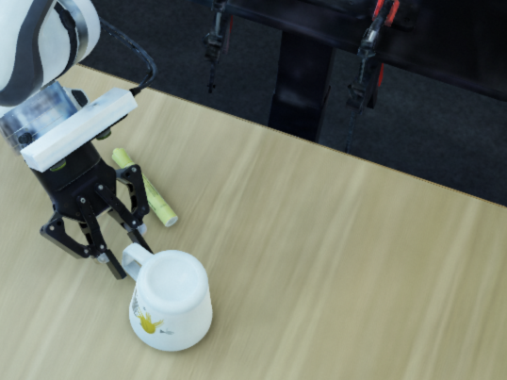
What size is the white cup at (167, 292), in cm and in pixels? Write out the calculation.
Real span ≈ 11.8 cm
Edge pixels: (162, 251), (176, 350)
Span in the image = √((176 - 162)² + (350 - 251)²) = 100 px
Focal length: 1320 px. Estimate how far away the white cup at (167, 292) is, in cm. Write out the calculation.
Depth = focal length · real span / span in the image = 1320 · 11.8 / 100 = 155.8 cm
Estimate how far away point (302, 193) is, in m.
1.60
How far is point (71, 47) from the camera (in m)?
1.39
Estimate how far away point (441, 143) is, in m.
2.51
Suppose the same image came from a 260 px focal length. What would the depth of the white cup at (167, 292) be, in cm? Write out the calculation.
Depth = focal length · real span / span in the image = 260 · 11.8 / 100 = 30.7 cm
